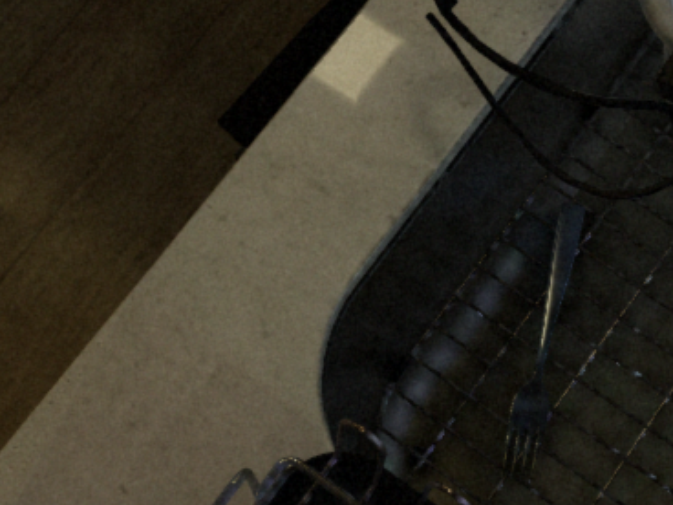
Looking at this photo, is the fork at (564, 251) or the spot at pixel (251, 344) farther from where the picture was taken? the fork at (564, 251)
Looking at this photo, is the spot at pixel (496, 202) or the spot at pixel (273, 200) farther from where the picture was taken? the spot at pixel (496, 202)
Looking at this photo, is the spot at pixel (476, 46) or the spot at pixel (79, 103) farther from where the picture was taken? the spot at pixel (79, 103)
Looking at this photo, is the spot at pixel (253, 160) or the spot at pixel (11, 418) farther from where the picture was taken? the spot at pixel (11, 418)
Between the fork at (564, 251) and the spot at pixel (496, 202), what's the distance in inches? 2.8 in
Using depth, how far is the spot at pixel (476, 46) from the spot at pixel (251, 344) in inches? 8.6 in
